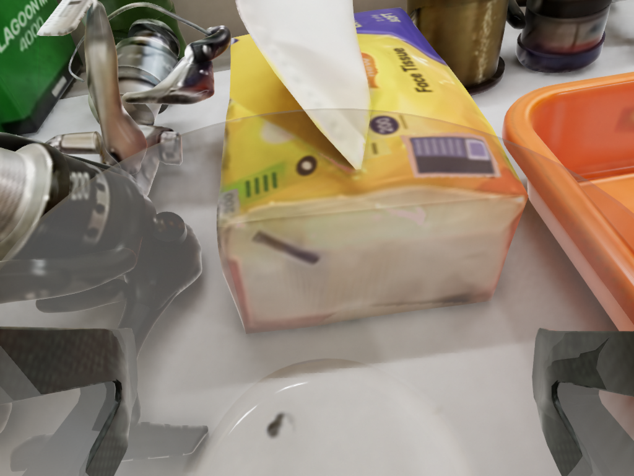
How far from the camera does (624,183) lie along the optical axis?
8.25 inches

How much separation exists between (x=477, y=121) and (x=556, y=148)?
76mm

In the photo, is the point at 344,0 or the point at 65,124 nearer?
the point at 344,0

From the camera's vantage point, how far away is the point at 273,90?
0.638ft

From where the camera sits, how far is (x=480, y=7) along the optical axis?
253mm

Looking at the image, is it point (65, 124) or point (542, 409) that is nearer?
point (542, 409)

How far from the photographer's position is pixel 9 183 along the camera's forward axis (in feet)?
0.442

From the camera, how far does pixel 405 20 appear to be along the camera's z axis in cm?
23.8

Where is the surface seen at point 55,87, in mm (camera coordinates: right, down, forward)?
(-221, -127, 362)

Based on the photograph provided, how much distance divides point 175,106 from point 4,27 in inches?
4.92

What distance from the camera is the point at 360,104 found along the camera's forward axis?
0.159 m

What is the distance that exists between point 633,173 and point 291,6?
184 mm

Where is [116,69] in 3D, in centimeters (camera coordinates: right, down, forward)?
(-9.3, -7.8, 20.0)

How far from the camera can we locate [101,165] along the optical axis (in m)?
0.205

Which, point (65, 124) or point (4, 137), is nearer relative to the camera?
point (4, 137)

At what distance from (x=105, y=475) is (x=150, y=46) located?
0.243 meters

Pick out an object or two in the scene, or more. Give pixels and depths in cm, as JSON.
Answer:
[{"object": "silver spinning reel", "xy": [151, 76], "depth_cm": 24.5}]

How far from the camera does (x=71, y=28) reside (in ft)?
0.516
